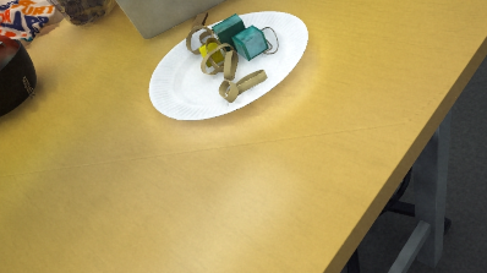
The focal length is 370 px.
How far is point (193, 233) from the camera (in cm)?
34.6
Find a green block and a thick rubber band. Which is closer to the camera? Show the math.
Green block: at (233, 25), depth ~ 49.3 cm
Thick rubber band: at (257, 77), depth ~ 43.7 cm
Depths: 43.7 < 49.3
Answer: thick rubber band
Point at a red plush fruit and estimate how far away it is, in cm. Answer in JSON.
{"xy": [6, 47], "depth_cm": 60.4}
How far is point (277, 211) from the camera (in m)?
0.332
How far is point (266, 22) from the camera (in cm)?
52.8
